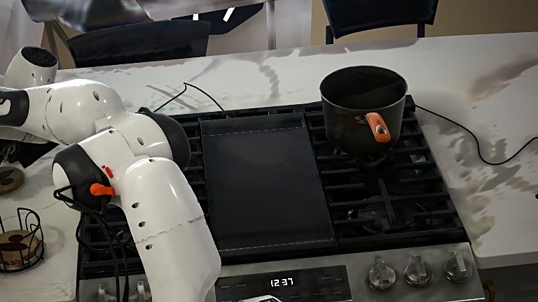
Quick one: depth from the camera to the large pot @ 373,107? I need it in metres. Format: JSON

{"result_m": 2.35}

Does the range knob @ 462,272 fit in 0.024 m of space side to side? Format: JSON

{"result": false}

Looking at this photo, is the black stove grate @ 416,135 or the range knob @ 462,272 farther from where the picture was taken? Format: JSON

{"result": "black stove grate"}

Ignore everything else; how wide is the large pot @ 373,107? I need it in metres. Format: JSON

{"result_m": 0.17}

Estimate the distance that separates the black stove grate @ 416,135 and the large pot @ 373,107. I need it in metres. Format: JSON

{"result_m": 0.12}

